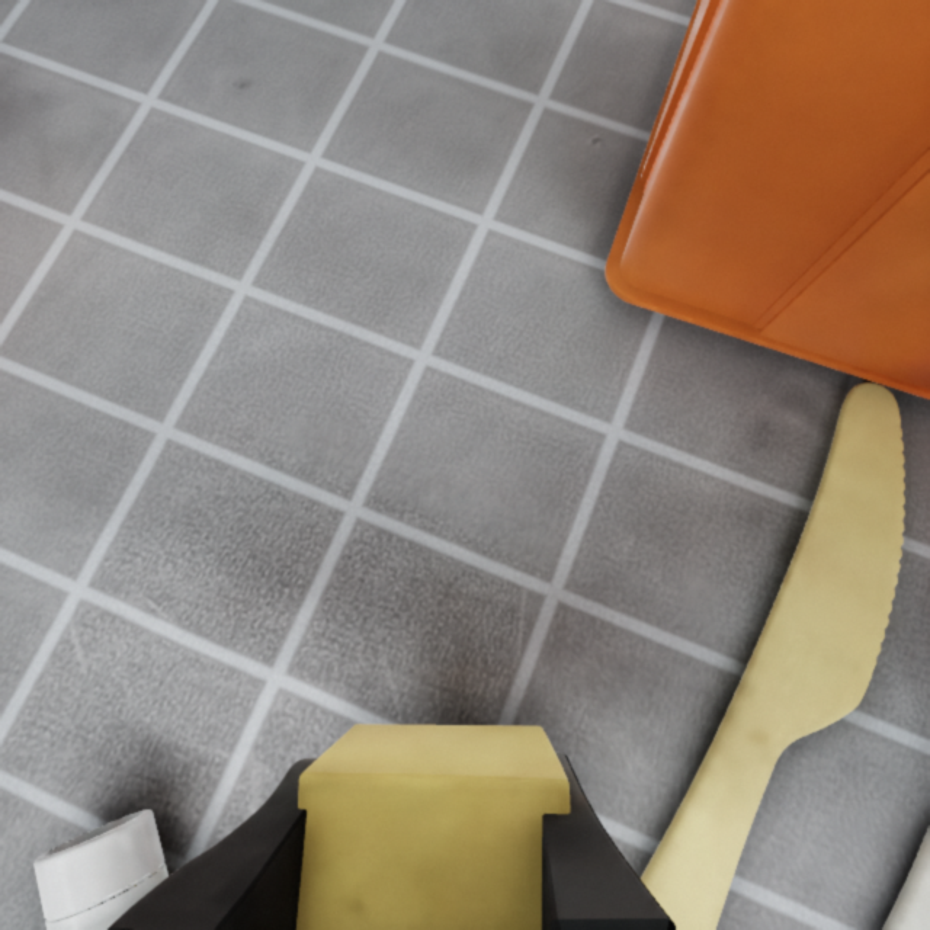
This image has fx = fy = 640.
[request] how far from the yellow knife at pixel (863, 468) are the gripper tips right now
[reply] The gap is 4 in.
